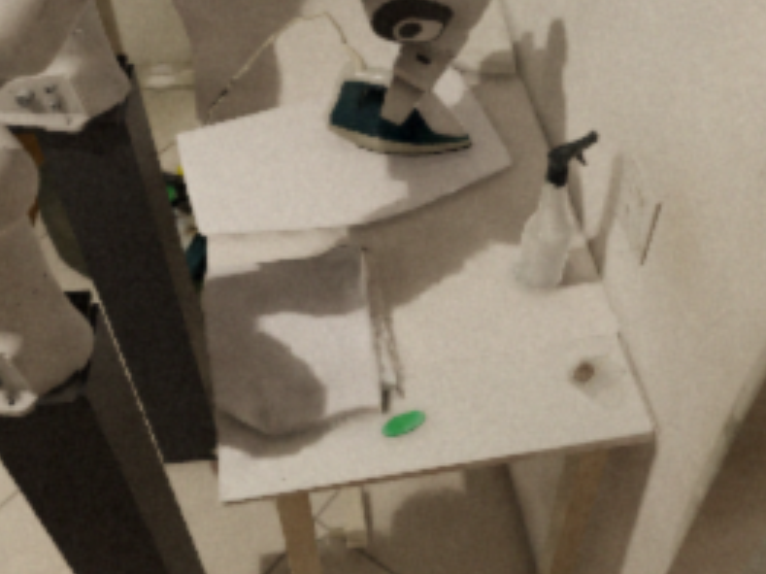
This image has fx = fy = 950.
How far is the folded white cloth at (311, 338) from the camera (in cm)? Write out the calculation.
True size ≈ 23.3 cm
Edges: (209, 356), (381, 327)
Size in pixels = √((381 − 209)² + (356 − 327)²) = 174 px
Distance from the camera = focal length × true size / size in pixels = 950 × 23.3 / 174 = 127.2 cm
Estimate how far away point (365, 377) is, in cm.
122.4
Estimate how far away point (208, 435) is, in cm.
213.5
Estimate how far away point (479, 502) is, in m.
2.15
